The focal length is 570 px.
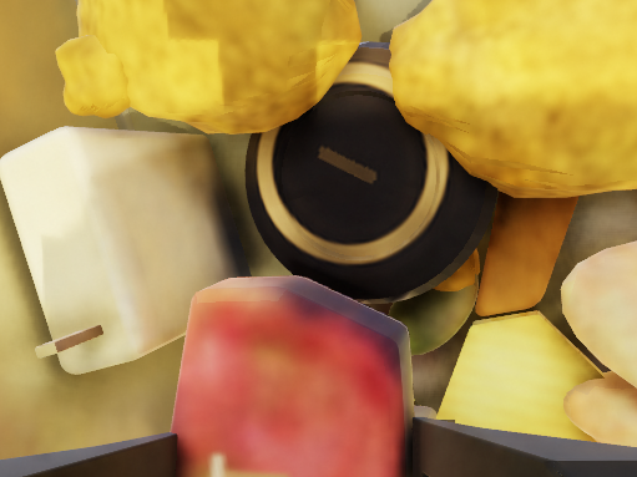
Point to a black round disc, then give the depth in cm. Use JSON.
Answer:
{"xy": [337, 203], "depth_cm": 14.4}

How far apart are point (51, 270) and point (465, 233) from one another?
3.84 inches

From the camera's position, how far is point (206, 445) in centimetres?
11.8

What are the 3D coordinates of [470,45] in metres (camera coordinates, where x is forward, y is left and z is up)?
(0.116, -0.031, 0.040)

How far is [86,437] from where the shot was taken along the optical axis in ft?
0.47

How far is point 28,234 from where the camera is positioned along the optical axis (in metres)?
0.14

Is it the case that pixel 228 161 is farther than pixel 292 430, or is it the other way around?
pixel 228 161

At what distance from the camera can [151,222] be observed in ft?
0.48

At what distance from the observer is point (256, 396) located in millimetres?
118

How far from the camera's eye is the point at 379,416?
0.379ft

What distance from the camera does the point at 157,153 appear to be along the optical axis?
0.512 feet

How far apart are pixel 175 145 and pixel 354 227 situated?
0.06m

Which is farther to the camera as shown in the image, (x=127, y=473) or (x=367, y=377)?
(x=367, y=377)

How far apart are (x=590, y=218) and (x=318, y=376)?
0.08 m

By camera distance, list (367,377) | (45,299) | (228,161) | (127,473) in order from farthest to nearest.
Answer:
(228,161), (45,299), (367,377), (127,473)

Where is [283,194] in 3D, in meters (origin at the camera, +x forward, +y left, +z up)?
(0.149, 0.009, 0.011)

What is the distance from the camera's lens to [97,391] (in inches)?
5.91

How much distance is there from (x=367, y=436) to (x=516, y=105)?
2.85 inches
